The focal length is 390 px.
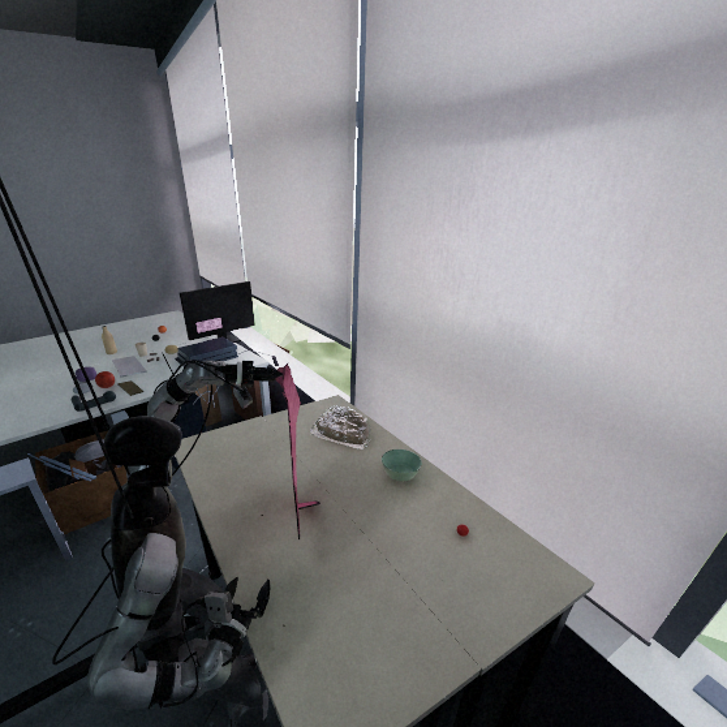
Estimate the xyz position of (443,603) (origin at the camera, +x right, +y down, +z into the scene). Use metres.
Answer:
(0.183, 0.612, 0.887)

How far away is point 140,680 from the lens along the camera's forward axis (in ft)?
1.803

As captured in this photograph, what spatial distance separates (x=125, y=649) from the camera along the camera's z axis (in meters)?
0.548

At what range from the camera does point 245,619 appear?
701mm

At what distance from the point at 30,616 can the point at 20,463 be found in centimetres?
70.8

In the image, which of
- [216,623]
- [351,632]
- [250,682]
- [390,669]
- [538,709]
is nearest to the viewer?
[216,623]

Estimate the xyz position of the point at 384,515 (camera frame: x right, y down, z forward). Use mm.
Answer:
(53, 511, 1145)

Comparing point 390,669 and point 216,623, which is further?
point 390,669

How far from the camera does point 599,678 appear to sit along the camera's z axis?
1099 millimetres

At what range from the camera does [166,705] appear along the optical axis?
1.839 ft

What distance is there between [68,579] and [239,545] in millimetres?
1390

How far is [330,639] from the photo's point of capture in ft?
2.553

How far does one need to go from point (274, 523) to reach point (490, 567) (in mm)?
607

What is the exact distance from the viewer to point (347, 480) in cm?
128.8

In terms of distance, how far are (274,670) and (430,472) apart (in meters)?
0.802

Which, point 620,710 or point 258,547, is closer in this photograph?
point 258,547

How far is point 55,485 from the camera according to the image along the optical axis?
1.807m
